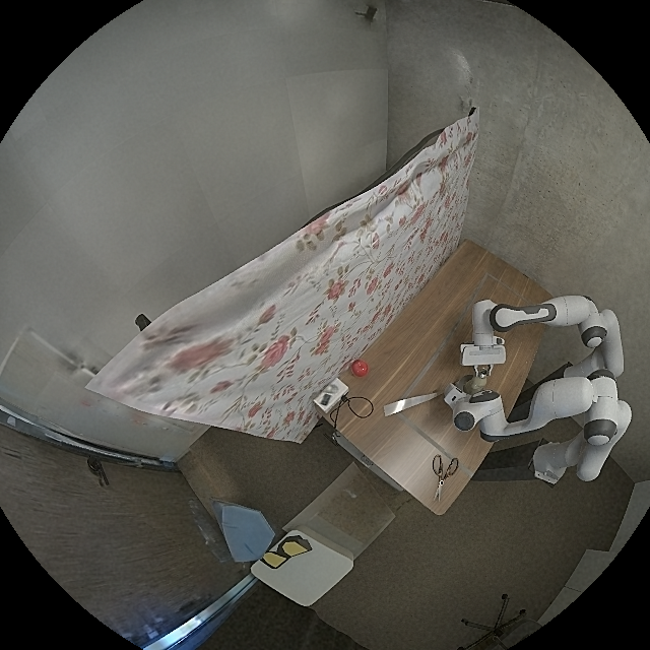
measured depth of the spot at x=523, y=401 - 1283 mm
the blue bin near x=251, y=538 depth - 1076 mm
est. distance the spot at x=355, y=395 to the white power strip box near x=325, y=403 - 141 mm
the white power strip box near x=325, y=403 depth - 1005 mm
the spot at x=427, y=76 depth estimate - 873 mm
the spot at x=355, y=395 depth (from camera) - 1058 mm
